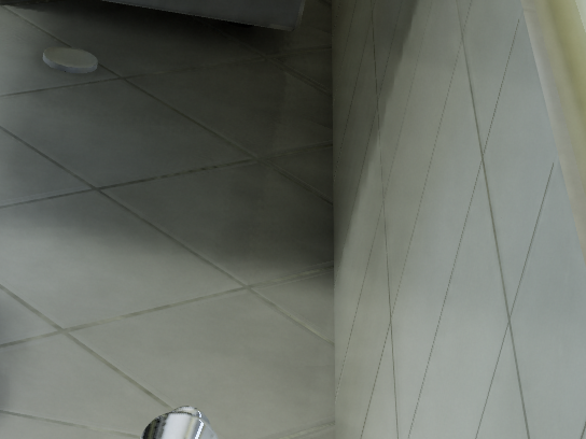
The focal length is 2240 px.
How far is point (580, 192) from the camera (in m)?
0.53
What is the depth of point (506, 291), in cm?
58.5
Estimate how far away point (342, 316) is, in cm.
98.9
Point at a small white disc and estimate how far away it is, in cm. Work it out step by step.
Position in the image: (73, 61)
Edge pixels: (43, 55), (97, 64)
Span in pixels = √((97 − 43)² + (64 − 55)²) = 55 px
Physical span ≈ 3.0 cm
Distance from the camera = focal length × physical span / span in pixels = 2240 × 3.0 / 55 = 122.2 cm
